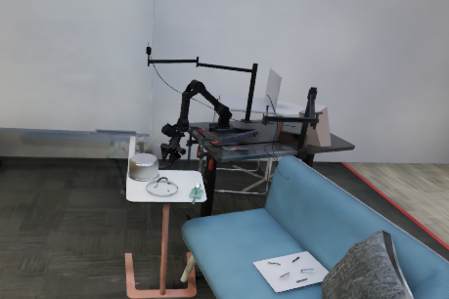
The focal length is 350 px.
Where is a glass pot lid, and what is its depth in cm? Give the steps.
Location: (159, 191)
Opposite edges: (145, 187), (177, 187)
Apparent span = 177 - 145 = 32 px
Real span ≈ 16.3 cm
Depth = focal length * real span / apparent span = 350 * 16.3 / 32 = 178.3 cm
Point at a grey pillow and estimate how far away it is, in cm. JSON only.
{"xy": [375, 284], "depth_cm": 116.0}
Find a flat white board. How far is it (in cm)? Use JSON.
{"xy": [300, 264], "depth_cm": 162.5}
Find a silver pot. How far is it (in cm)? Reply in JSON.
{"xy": [141, 164], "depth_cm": 186.0}
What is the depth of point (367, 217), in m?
1.454
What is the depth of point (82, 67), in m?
2.680
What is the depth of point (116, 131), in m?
2.916
